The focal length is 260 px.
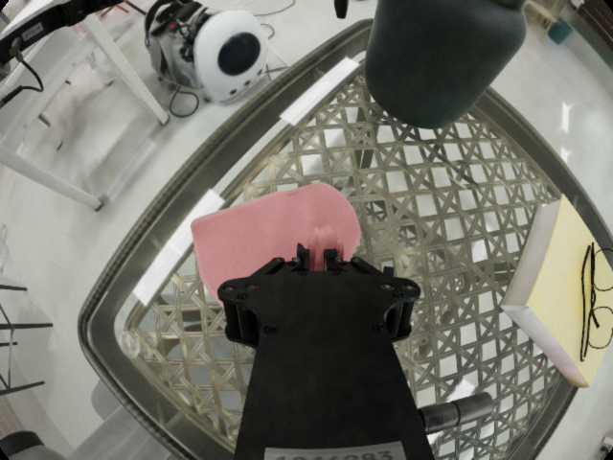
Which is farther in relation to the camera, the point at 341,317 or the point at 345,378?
the point at 341,317

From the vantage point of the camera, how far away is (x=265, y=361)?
2.69 inches

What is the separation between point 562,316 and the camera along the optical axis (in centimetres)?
17.2

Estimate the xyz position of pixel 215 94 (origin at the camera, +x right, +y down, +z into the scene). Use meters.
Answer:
(-0.369, -0.553, 0.913)

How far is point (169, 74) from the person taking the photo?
2.995 ft

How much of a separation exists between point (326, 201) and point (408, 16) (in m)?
0.17

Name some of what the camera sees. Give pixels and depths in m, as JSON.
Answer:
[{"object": "black framed eyeglasses", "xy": [597, 263], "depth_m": 0.170}, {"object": "pale yellow book", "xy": [549, 303], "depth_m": 0.176}]

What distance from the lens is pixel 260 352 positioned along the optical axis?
0.07 metres

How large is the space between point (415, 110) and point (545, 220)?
8.31 inches

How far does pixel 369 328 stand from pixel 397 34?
218 millimetres

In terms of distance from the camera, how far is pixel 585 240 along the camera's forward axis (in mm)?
187

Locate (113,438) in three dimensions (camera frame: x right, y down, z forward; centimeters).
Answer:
(-41.8, 45.1, 31.6)

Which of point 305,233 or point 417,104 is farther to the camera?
point 417,104

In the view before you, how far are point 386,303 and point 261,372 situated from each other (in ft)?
0.18

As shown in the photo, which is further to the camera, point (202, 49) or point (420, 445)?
point (202, 49)

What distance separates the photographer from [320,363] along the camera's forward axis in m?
0.07

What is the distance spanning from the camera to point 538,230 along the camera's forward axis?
0.23 m

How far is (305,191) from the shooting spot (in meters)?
0.21
